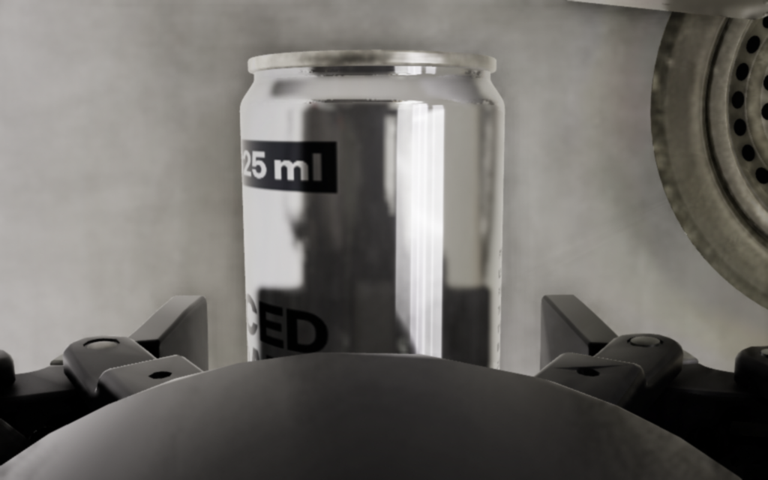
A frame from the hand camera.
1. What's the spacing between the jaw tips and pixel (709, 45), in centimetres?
about 10.4 cm
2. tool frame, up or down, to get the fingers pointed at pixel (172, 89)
up
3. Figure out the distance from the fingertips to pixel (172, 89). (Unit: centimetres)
about 8.3 cm
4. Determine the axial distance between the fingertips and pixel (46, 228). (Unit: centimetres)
about 3.5 cm
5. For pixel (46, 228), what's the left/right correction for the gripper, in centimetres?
9.1 cm to the left
